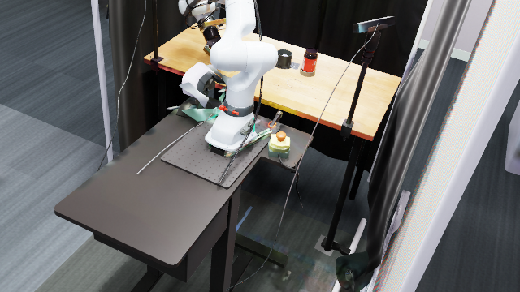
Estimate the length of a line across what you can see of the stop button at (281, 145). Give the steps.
Real size ~ 8.8 cm
Endpoints: (268, 145), (290, 145)
Apparent size = 290 - 268 = 22 px
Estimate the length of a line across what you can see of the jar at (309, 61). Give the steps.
Real size ~ 12.4 cm
Endpoints: (307, 72), (312, 47)
Apparent size = sqrt((312 - 307)**2 + (72 - 47)**2) = 25 px
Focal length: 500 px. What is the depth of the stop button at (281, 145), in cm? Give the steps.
Depth = focal length * real size / apparent size = 500 * 8.8 / 22 = 200.0 cm
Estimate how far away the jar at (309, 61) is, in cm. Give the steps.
Depth = focal length * real size / apparent size = 500 * 12.4 / 25 = 248.0 cm
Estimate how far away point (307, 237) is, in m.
2.84
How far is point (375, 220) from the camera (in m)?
2.70
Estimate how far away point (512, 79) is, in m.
0.78
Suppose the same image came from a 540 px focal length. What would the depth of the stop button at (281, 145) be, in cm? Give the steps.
Depth = focal length * real size / apparent size = 540 * 8.8 / 22 = 216.0 cm
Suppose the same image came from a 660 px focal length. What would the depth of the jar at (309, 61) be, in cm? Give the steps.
Depth = focal length * real size / apparent size = 660 * 12.4 / 25 = 327.4 cm
